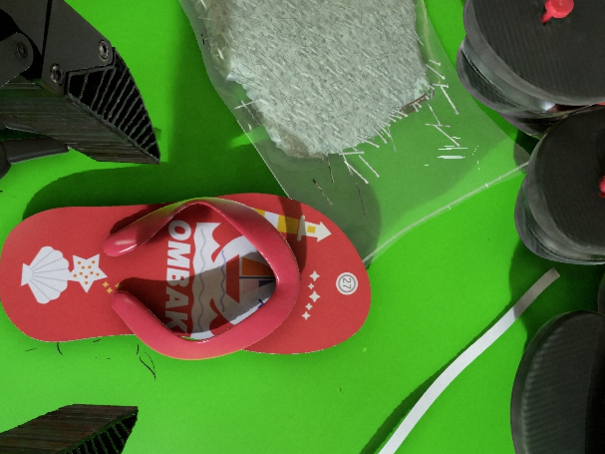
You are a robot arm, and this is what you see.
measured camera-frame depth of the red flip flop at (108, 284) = 224 millimeters
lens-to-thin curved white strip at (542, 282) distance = 290 millimeters
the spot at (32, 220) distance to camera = 222 millimeters
